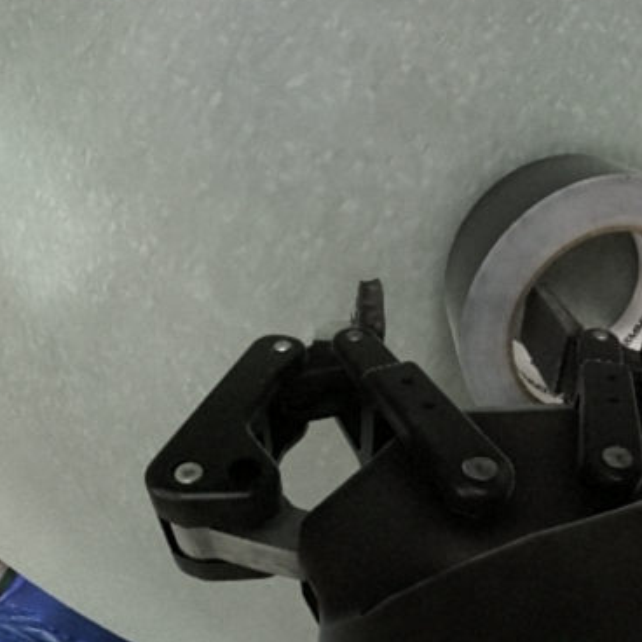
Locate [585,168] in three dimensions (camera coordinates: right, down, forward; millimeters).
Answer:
(93, -52, 147)

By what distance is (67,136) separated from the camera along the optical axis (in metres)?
0.200

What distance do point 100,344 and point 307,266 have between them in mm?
127

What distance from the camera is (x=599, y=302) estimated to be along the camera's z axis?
0.670ft

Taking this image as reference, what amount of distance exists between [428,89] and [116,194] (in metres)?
0.148

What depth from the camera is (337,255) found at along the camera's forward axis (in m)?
0.210

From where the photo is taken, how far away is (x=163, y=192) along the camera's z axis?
0.680 feet

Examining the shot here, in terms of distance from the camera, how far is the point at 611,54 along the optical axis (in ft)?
0.506

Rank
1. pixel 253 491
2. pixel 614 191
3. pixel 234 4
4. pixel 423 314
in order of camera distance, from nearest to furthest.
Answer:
pixel 253 491, pixel 614 191, pixel 234 4, pixel 423 314

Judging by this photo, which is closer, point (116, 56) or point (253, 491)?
point (253, 491)

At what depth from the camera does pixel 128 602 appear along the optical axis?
38.9 cm

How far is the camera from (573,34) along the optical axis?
0.153m

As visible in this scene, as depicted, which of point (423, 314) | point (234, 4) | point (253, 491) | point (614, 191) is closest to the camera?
point (253, 491)

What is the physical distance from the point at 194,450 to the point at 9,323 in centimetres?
23.9

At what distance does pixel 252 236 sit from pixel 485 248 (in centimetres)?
10.3

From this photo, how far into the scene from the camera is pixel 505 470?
7.2 centimetres

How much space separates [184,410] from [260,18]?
201 millimetres

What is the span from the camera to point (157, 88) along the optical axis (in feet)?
0.610

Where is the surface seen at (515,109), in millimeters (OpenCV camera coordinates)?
(78, -85, 172)

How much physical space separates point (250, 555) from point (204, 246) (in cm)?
16.1

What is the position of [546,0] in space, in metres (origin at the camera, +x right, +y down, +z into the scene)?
(0.089, -0.127, 0.149)

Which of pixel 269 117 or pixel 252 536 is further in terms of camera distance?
pixel 269 117

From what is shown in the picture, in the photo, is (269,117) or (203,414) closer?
(203,414)
